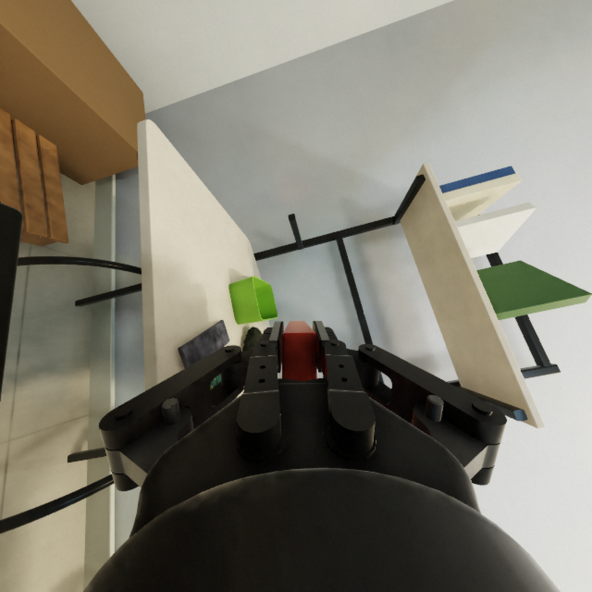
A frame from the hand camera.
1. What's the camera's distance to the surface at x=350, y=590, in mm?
16 millimeters
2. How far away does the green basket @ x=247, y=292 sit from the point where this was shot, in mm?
413 millimeters
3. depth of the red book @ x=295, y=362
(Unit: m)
0.130 meters
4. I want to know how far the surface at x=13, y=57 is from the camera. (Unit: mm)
511 millimeters
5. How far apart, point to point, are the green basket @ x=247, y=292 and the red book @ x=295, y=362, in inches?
12.0 inches
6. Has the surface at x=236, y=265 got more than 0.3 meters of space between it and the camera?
yes
